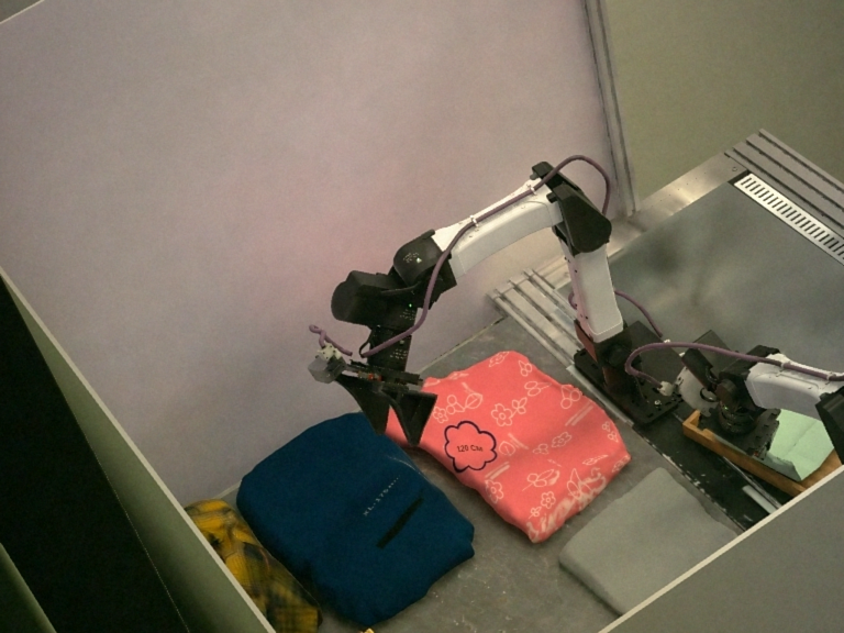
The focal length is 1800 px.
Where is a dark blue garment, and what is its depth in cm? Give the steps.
Pixel: (335, 540)
Endpoints: (297, 574), (414, 463)
Size in pixels = sqrt((414 - 297)**2 + (574 - 463)**2) = 161 px
True size ~ 24.7 cm
Distance from the camera = focal length * true size / size in pixels = 1800 * 24.7 / 161 = 276.1 cm
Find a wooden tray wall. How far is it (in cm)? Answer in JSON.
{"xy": [690, 430], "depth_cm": 277.5}
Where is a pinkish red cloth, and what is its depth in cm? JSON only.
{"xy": [541, 445], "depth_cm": 282.0}
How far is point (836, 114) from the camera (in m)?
4.381
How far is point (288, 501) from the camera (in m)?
2.805
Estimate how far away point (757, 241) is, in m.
3.059
